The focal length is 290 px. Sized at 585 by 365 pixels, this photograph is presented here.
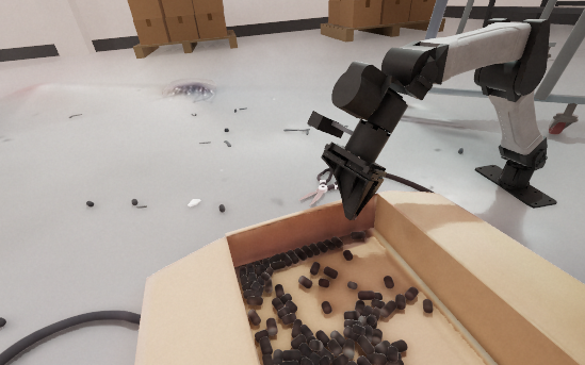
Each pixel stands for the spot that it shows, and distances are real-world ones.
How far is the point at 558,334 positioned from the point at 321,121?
41.0 centimetres

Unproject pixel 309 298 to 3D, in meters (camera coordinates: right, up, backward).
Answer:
(0.028, -0.206, -0.491)

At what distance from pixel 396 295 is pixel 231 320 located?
0.276 metres

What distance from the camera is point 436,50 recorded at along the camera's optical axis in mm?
434

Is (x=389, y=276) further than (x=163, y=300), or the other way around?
(x=389, y=276)

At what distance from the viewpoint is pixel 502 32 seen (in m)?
0.477

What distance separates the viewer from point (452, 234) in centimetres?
47.5

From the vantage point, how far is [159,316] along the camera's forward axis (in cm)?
41.3

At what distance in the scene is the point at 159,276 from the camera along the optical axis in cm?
48.2

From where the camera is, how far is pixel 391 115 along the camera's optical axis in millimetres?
452

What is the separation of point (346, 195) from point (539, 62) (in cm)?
40.6

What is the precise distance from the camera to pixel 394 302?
1.511 ft

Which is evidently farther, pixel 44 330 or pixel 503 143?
pixel 503 143

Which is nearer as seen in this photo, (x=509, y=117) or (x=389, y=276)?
(x=389, y=276)

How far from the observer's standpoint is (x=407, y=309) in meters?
0.466

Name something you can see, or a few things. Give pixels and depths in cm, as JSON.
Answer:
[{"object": "crumpled clear plastic wrap", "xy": [201, 88], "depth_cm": 181.8}]

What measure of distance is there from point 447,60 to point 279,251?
17.16 inches

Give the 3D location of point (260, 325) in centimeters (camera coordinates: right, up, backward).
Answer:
(-5.3, -23.5, -45.3)
